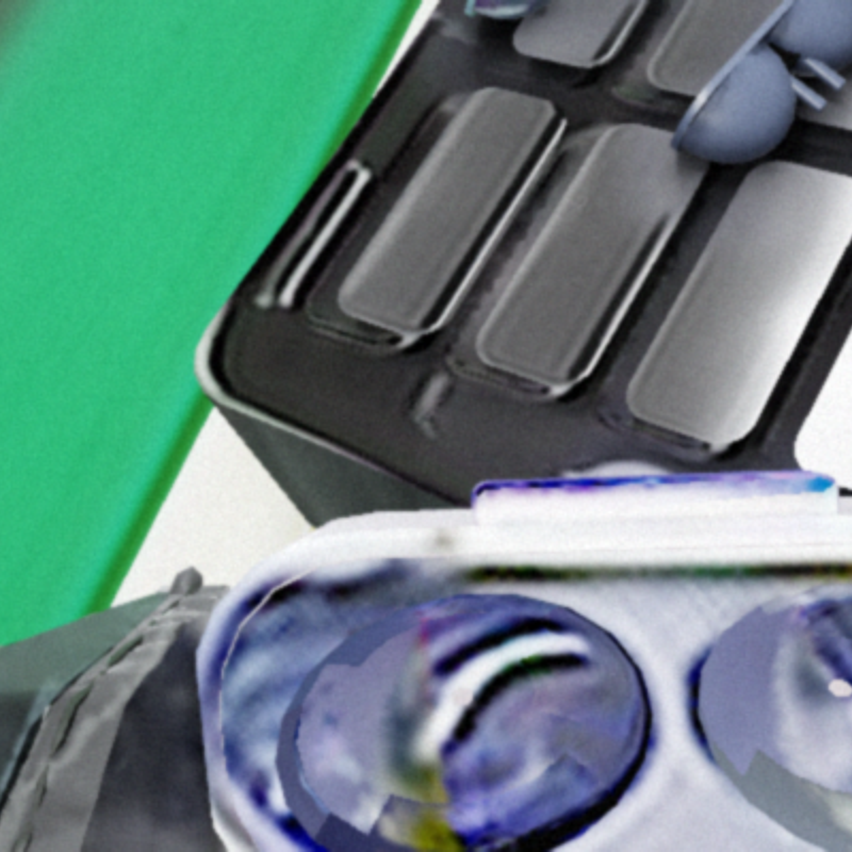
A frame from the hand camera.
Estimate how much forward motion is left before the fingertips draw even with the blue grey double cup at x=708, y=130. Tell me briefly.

19.3 cm or so.

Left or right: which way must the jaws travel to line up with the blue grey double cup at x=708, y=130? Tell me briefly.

Right, judging by the image.

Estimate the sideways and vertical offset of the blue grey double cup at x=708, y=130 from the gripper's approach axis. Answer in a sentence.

Move 3.0 cm to the right and 1.9 cm down.

